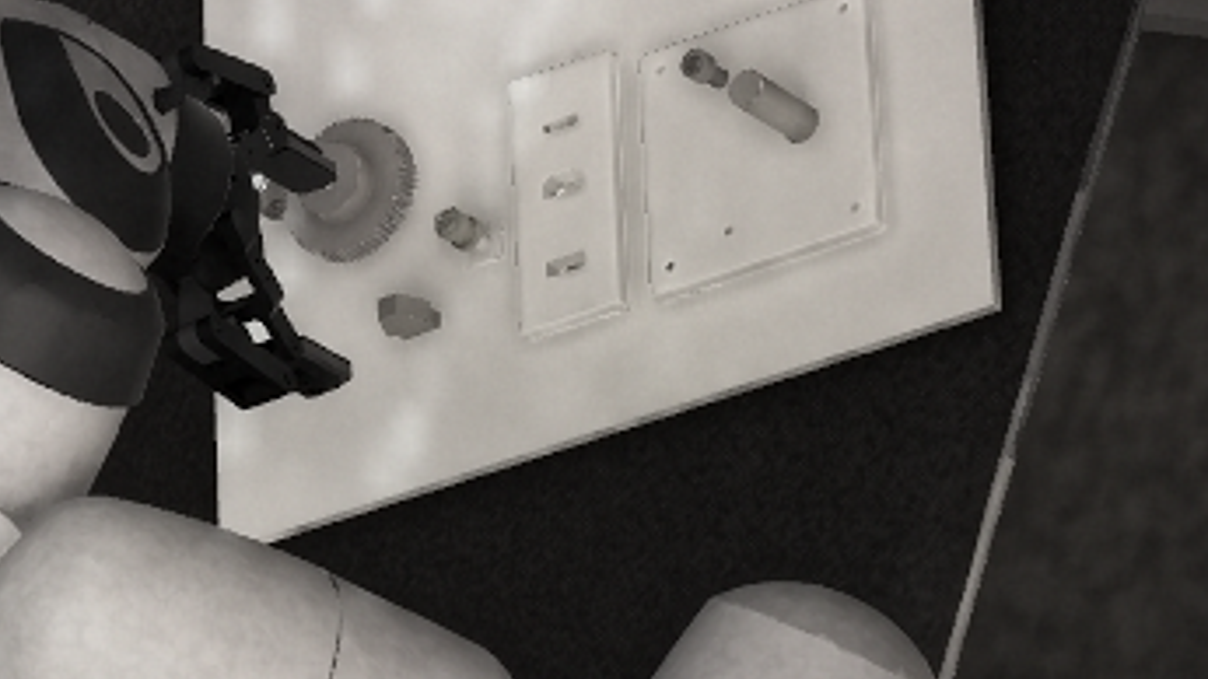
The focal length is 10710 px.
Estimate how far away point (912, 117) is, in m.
4.355
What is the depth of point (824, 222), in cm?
435.3
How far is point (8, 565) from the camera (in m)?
3.729
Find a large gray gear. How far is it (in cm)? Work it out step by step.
Pixel: (344, 211)
Edge pixels: (318, 254), (386, 126)
Size in the image = √((386 - 318)² + (254 - 126)²) = 145 px
True size ≈ 6.1 cm
Distance from the camera = focal length · true size / size in the image = 10710 · 6.1 / 145 = 450.6 cm
